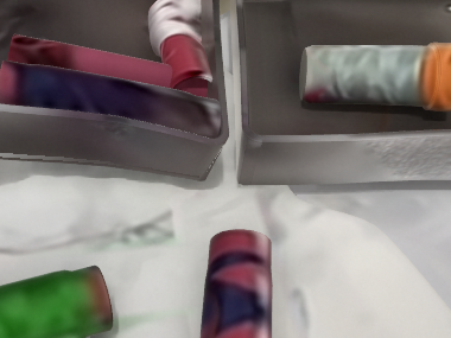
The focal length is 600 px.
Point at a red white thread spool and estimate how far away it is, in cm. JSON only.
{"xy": [172, 23], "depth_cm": 18.0}
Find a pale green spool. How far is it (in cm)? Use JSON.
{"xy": [432, 65], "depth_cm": 17.0}
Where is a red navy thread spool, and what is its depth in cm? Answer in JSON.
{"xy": [249, 282], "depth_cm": 13.7}
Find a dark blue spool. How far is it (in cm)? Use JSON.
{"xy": [82, 91], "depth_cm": 14.0}
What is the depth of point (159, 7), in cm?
18.9
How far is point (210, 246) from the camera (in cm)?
15.1
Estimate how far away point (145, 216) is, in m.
0.166
